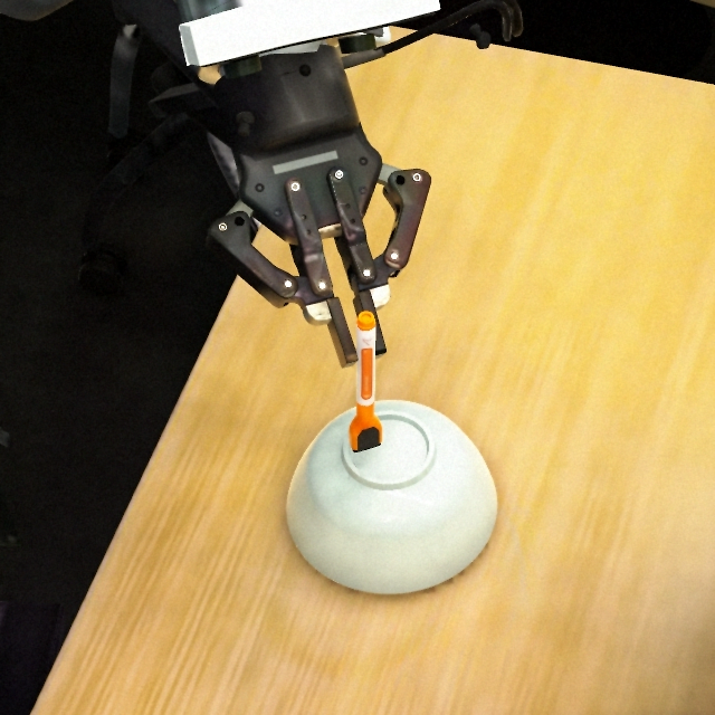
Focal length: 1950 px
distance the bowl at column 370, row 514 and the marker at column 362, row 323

My estimate is 0.15m.

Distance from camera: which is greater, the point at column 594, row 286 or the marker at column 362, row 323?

That's the point at column 594, row 286.

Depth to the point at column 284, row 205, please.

About 1.08m.

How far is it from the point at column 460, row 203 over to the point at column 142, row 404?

0.91m or so.

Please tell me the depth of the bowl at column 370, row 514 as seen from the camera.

Depth: 1.15m.

